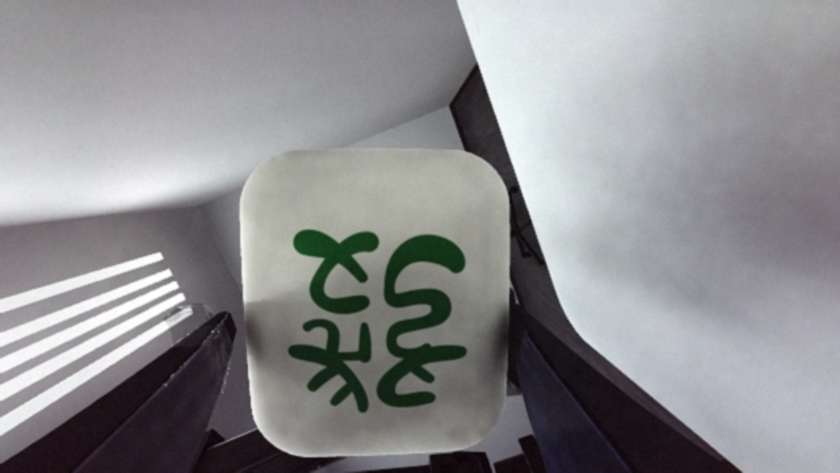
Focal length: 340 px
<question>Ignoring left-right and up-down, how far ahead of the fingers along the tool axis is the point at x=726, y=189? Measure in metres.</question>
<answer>Roughly 0.054 metres.</answer>
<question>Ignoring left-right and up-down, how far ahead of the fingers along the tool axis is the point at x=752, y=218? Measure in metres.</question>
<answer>Roughly 0.041 metres.</answer>
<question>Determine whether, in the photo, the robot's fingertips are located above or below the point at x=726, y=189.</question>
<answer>The robot's fingertips appear below the point at x=726, y=189 in the photo.</answer>
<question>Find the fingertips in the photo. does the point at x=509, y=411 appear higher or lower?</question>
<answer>The point at x=509, y=411 is lower in the photo.</answer>
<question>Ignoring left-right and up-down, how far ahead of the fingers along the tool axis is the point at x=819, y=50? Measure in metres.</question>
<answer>Roughly 0.033 metres.</answer>
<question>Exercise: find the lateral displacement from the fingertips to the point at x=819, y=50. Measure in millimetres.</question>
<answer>Looks like 141 millimetres to the right.</answer>
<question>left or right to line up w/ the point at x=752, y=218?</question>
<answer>Right, that's it.</answer>
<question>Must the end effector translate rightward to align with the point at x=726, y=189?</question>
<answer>Yep</answer>
